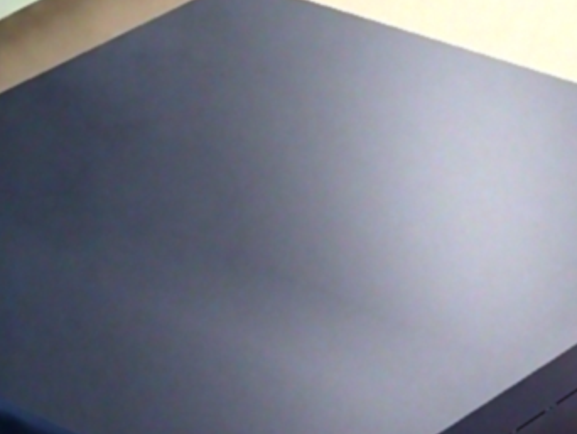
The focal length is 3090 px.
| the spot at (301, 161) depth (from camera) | 1.33 metres |
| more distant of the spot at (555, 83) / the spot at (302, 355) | The spot at (555, 83) |
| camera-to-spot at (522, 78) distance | 1.38 metres |
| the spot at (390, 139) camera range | 1.34 metres |
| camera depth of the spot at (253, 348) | 1.19 metres |
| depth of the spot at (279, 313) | 1.21 metres |
